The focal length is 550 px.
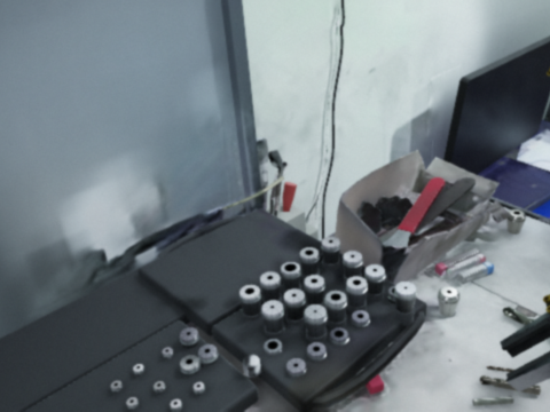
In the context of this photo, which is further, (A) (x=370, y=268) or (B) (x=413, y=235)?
(B) (x=413, y=235)

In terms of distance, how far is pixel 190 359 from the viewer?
0.711 metres

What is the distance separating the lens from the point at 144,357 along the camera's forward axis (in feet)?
2.418

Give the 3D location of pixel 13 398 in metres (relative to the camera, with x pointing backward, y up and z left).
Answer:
(-0.701, -0.240, 0.325)

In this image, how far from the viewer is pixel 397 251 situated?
0.797 metres

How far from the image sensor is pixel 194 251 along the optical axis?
0.918 metres

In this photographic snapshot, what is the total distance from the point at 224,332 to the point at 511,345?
0.373 meters

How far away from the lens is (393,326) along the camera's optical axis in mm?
742

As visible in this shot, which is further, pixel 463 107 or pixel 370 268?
pixel 463 107

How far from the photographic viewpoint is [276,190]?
3.637 feet

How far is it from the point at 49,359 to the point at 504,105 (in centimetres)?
144.2

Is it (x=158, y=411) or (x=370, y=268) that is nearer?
(x=158, y=411)

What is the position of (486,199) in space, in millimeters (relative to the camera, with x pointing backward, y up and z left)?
(-962, 11, -380)

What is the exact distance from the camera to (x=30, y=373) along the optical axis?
735 mm

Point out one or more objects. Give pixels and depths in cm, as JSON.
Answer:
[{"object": "monitor", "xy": [480, 125], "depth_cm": 158.5}, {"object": "tray collet", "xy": [313, 295], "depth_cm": 76.0}, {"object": "red handled spanner wrench", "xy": [427, 199], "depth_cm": 96.7}, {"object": "small silver pin", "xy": [504, 401], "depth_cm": 65.0}]

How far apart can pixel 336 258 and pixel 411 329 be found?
0.164 m

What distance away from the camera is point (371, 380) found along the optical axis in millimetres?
686

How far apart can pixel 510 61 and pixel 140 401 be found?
136.2cm
